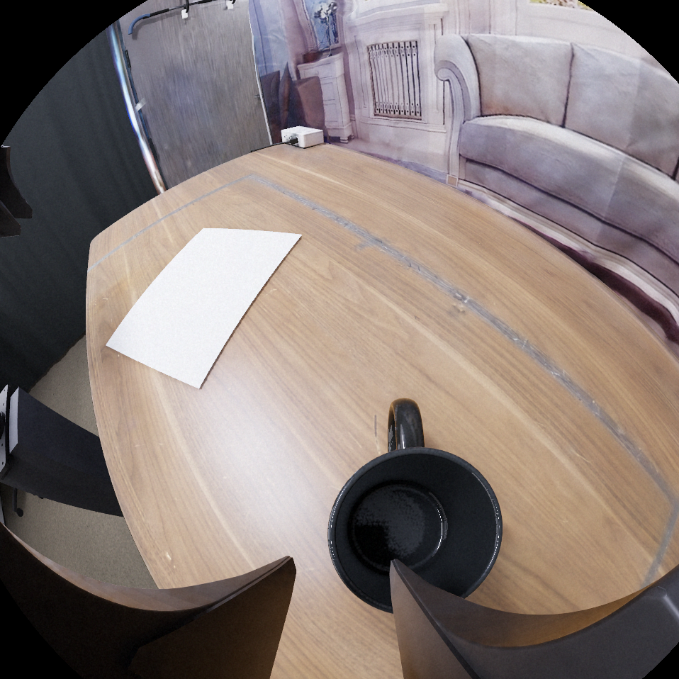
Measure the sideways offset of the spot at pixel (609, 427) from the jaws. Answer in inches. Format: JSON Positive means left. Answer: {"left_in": -12}
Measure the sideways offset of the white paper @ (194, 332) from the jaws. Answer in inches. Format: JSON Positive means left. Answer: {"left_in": 8}
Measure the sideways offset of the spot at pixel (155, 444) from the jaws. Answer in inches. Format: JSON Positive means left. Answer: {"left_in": 8}
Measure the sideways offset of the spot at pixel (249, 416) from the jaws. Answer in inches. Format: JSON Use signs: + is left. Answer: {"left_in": 4}
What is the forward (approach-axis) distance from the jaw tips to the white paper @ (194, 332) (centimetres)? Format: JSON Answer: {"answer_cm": 25}
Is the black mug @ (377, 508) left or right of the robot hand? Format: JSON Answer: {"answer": "right"}
